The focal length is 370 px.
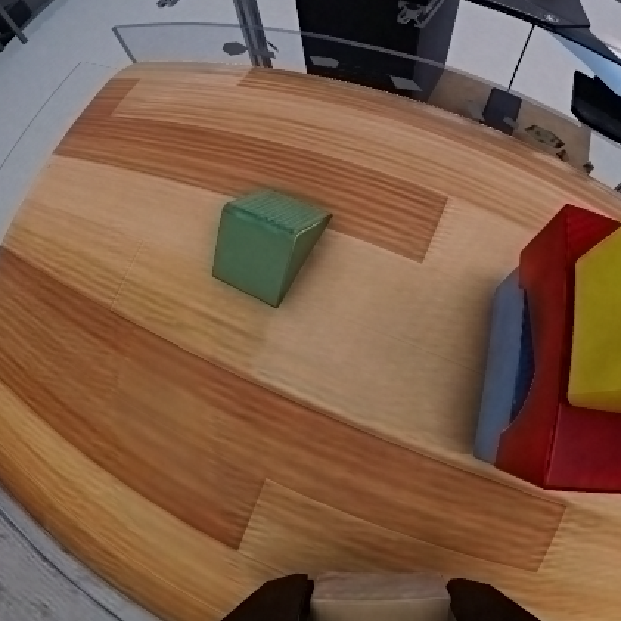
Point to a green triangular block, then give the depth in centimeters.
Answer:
(261, 269), 12.3 centimeters

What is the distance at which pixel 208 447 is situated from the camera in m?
0.120

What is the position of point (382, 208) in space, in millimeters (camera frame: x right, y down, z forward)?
(26, -38, 133)

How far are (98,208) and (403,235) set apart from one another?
140 mm

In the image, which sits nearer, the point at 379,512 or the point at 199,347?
the point at 379,512

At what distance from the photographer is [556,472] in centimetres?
5.1

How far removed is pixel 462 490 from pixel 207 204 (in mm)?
143

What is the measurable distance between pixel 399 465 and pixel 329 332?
0.049 meters

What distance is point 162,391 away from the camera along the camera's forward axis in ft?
0.418

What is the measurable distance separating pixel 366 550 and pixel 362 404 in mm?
50

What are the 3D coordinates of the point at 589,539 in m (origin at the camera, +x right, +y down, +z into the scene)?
(0.100, 0.083, 0.089)

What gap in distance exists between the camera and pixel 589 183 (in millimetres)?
125

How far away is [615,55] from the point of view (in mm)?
126

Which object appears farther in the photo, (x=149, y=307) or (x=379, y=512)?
(x=149, y=307)

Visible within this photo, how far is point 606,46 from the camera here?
0.129 metres

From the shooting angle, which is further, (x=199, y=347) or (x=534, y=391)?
(x=199, y=347)

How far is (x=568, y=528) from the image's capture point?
0.303 feet

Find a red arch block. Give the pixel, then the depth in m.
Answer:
(612,450), 0.050 m

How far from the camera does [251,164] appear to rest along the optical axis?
0.483 ft
